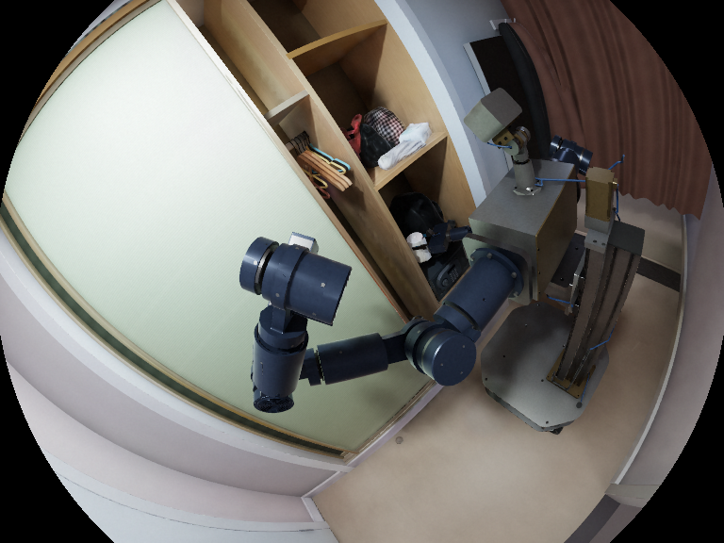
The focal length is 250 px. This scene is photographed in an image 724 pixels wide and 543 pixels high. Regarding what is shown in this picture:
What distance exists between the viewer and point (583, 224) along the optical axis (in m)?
1.577

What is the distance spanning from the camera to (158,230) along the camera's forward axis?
0.508 metres

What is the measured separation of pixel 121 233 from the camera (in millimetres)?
446

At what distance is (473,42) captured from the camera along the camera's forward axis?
70.7cm

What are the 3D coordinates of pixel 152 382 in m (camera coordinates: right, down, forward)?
(-0.729, 0.385, 0.606)

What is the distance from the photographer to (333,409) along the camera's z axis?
1.051m

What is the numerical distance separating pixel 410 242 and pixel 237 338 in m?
0.832

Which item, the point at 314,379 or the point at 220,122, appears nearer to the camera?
the point at 314,379

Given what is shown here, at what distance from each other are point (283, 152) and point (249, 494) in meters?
1.648

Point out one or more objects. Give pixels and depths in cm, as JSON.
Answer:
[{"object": "reddish-brown draped fabric", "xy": [559, 105], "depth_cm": 97.3}]

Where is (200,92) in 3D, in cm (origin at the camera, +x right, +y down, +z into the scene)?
(-41.5, -45.9, 44.1)

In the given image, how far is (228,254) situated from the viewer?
2.076 ft

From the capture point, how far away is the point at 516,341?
1.030 metres

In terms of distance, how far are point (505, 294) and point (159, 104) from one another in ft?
3.033

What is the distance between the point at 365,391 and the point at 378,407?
205mm

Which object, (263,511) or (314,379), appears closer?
(314,379)

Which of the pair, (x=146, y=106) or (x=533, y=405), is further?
(x=533, y=405)

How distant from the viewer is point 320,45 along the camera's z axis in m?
0.596
